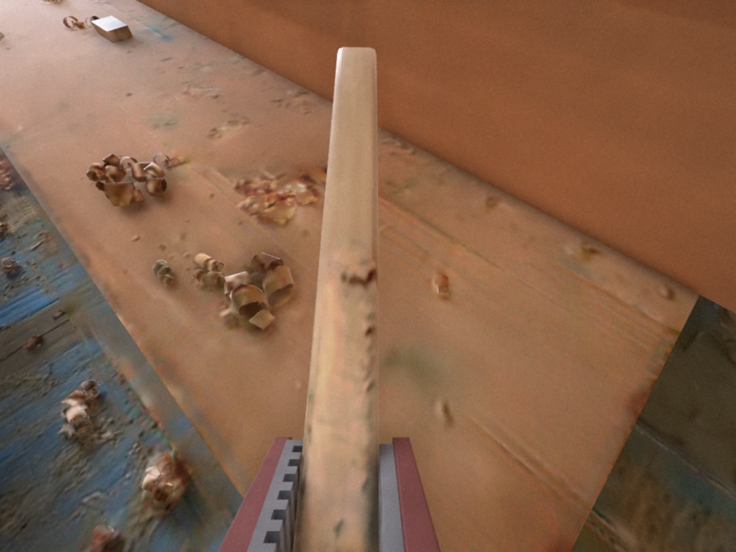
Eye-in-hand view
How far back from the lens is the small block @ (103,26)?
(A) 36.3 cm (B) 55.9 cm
A
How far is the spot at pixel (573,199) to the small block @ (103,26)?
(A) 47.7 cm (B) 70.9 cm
A
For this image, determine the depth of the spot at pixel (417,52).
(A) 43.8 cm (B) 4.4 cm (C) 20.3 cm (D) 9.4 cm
C
